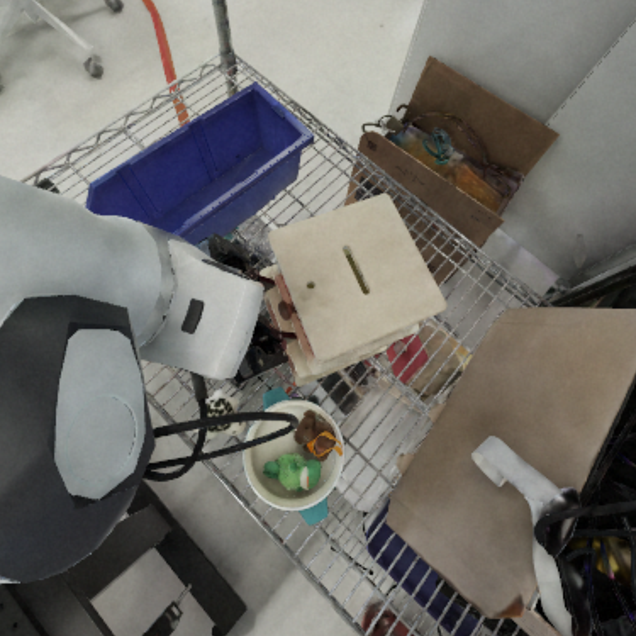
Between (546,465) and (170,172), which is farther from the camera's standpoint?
(170,172)

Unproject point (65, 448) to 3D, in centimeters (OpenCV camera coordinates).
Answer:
(-9.6, 4.6, 16.8)

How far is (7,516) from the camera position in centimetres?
15.7

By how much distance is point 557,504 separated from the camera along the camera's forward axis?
1.306ft

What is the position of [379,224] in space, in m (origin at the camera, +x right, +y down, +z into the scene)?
(0.068, -0.110, 0.454)

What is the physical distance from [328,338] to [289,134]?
1.188ft

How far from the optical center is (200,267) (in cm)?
25.6

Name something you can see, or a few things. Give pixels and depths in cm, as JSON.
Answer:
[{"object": "brown toy", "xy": [324, 441], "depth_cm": 58.5}, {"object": "white strap", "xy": [548, 506], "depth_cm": 39.9}, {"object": "black cables", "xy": [594, 546], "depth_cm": 40.1}, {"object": "wooden box", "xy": [373, 297], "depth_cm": 43.3}]

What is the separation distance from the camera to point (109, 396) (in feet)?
0.618

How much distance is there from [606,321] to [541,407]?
0.136 m

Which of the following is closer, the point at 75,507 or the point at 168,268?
the point at 75,507

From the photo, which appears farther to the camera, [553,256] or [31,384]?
[553,256]

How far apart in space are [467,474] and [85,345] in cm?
48.1

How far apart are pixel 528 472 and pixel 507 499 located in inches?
2.50

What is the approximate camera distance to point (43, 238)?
0.183 metres

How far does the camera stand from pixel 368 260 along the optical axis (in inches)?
17.42

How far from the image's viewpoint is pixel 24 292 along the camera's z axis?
176mm

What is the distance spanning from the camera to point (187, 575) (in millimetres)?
1134
